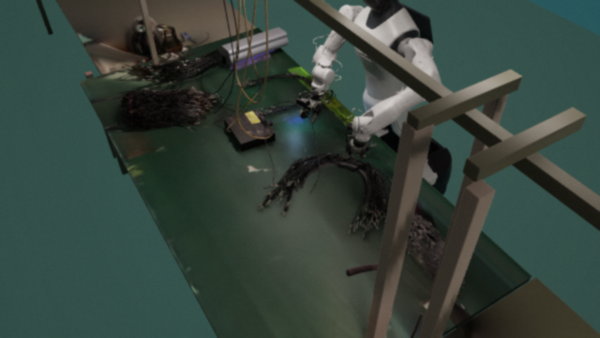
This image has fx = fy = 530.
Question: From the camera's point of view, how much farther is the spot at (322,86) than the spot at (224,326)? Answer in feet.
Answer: About 2 ft.

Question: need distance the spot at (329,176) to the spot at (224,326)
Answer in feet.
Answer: About 3 ft.

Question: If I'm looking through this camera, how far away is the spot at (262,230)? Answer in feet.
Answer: About 8 ft.

